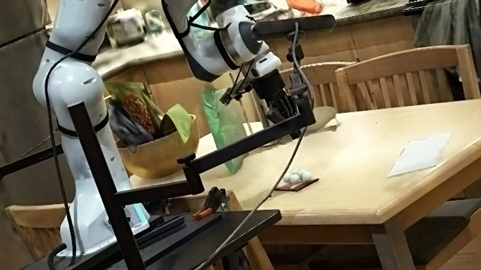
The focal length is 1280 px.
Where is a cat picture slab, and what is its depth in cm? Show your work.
Position in the image: (295, 186)
Opposite edges: (276, 190), (318, 180)
Size in pixels = sqrt((318 - 276)^2 + (190 - 180)^2) = 43 px
Actual size: about 11.3 cm
Distance from the camera = focal length * actual size / size in pixels = 1280 * 11.3 / 43 = 336.4 cm
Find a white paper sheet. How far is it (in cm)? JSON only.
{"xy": [432, 147], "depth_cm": 309.7}
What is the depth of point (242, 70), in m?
3.111
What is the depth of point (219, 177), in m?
3.544
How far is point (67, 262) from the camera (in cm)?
266.2
